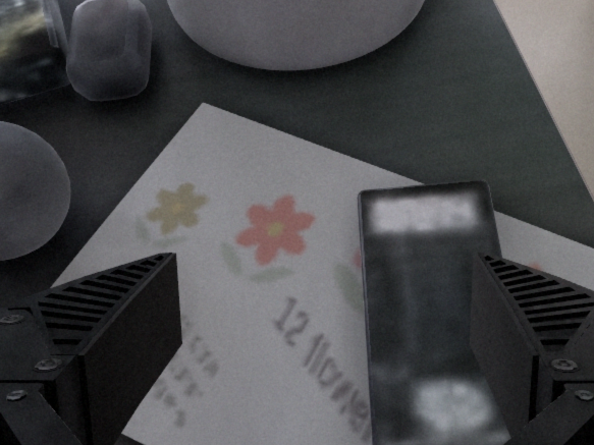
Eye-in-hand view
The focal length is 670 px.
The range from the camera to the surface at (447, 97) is 32.7 centimetres.
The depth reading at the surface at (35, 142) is 27.9 centimetres.
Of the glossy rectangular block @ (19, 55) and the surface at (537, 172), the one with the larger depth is the glossy rectangular block @ (19, 55).
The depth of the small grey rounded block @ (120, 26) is 34.4 centimetres.
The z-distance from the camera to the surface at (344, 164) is 30.3 centimetres.
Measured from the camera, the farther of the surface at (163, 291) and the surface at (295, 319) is the surface at (295, 319).
